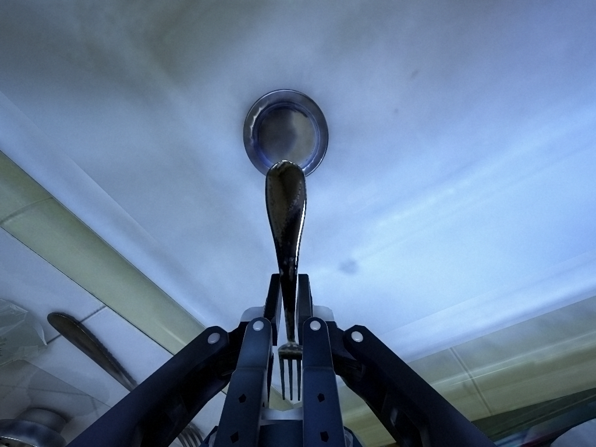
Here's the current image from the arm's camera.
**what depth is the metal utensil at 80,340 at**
The camera is 0.152m from the metal utensil at 80,340.

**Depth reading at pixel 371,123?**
The camera is 0.256m from pixel 371,123.

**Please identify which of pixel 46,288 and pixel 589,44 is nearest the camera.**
Pretty sure it's pixel 46,288.

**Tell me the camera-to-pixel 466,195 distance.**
About 0.260m from the camera.

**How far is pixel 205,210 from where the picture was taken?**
0.235m from the camera.

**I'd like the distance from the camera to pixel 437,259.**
Around 0.229m.

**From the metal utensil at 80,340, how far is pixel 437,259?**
Around 0.337m.

